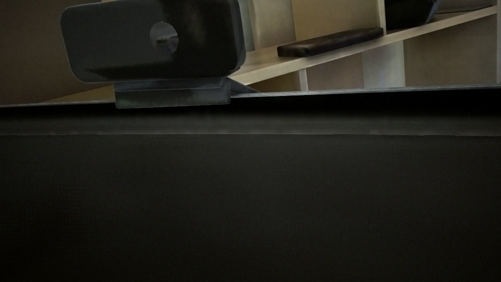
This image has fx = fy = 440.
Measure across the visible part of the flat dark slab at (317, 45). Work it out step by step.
Physical size ~ 19.0 cm
Edges: (277, 55), (383, 30)
Apparent size = sqrt((383 - 277)**2 + (55 - 30)**2) = 109 px
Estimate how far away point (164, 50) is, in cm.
18.5
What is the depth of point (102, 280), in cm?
24.5
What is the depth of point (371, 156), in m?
0.166
